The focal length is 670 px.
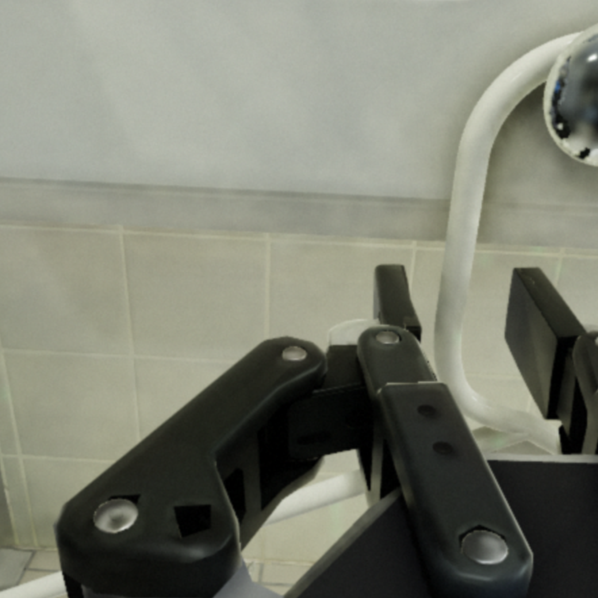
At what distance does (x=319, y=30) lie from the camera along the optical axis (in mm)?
150

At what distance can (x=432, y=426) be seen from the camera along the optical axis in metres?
0.099

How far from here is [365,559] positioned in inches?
3.35

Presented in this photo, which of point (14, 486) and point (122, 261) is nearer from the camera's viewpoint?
point (122, 261)

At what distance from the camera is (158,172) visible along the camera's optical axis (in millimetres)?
167

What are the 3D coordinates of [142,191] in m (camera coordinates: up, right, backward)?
(0.028, -0.040, -0.171)

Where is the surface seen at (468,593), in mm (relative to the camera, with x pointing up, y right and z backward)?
(-33, 19, -74)

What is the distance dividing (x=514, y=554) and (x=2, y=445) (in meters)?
0.609

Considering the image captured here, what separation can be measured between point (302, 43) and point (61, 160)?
0.066 m

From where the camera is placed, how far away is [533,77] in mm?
145

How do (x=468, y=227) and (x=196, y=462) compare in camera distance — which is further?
(x=468, y=227)

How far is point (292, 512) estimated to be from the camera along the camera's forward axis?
204mm

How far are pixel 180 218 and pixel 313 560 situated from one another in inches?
21.50

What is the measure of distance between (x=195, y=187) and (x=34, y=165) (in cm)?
4.0

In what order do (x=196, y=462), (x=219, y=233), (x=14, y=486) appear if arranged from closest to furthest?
(x=196, y=462) < (x=219, y=233) < (x=14, y=486)

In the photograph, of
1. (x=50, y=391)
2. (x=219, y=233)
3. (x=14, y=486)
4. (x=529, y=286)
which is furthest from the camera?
(x=14, y=486)

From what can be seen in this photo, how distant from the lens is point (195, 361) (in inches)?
21.78

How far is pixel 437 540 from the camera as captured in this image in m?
0.079

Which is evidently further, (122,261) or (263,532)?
(263,532)

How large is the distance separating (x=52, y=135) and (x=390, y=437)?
115 millimetres

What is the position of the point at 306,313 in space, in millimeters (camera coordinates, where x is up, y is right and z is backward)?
(-11, 6, -526)

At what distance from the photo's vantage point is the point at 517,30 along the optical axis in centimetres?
14.8
